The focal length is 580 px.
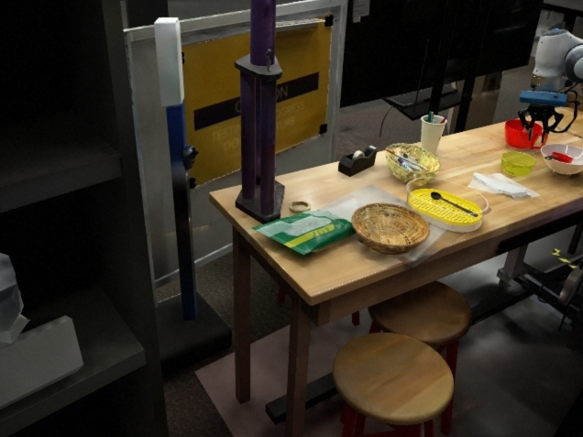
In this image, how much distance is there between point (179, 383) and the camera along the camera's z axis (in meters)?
2.38

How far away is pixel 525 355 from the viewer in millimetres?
2582

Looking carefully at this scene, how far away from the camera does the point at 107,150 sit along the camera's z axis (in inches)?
34.30

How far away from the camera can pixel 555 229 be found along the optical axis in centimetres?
199.9

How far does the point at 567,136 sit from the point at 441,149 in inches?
23.13

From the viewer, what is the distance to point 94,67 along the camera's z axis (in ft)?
2.80

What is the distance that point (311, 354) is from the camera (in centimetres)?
254.4

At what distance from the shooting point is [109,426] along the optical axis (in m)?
1.57

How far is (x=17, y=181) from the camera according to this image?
780 millimetres

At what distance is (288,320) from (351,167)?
1044mm

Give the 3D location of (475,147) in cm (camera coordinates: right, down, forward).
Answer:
(70.8, -27.2, 222.2)

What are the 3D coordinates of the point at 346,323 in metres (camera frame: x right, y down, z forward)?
(0.262, 0.497, 2.722)

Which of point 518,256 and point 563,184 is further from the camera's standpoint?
point 518,256

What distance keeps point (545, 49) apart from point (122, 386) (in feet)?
5.02

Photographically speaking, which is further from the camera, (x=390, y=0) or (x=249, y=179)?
(x=390, y=0)

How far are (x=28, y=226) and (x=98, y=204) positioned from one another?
0.28m

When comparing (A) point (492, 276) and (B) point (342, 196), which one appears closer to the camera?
(B) point (342, 196)
